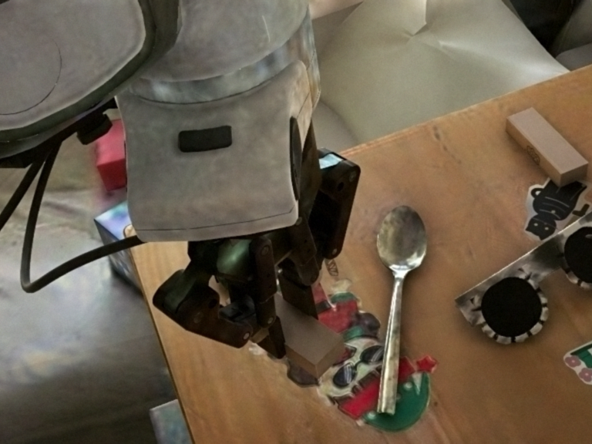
Query: What's the distance to the spot at (192,95) from the camera position? Answer in meters.
Result: The z-distance from the camera to the spot at (192,95) is 0.344 m.
Query: Let me check the distance from the wooden block located at (312,354) to the spot at (267,336). Answer in meters.
Result: In the real scene, the wooden block located at (312,354) and the spot at (267,336) are separated by 0.034 m, point to point.
Query: I'd like the distance from the camera to the wooden block located at (312,354). Answer in meters.
Result: Measured from the camera, the wooden block located at (312,354) is 0.507 m away.
Query: Please compute the straight-line distance between the metal spoon located at (399,245) and the spot at (487,132). Answer in meters.
Result: Going straight from the metal spoon located at (399,245) to the spot at (487,132) covers 0.142 m.
Query: Depth estimate for the spot at (209,378), please. Answer in meters.
Result: The distance between the lens and the spot at (209,378) is 0.593 m.
Query: From where the camera stands, is the metal spoon located at (399,245) or the spot at (267,336) closer?
Result: Measured from the camera, the closer of the metal spoon located at (399,245) and the spot at (267,336) is the spot at (267,336).
Query: Camera-to-spot at (364,190) range? Answer in meters.
Result: The spot at (364,190) has a depth from the camera of 0.695 m.
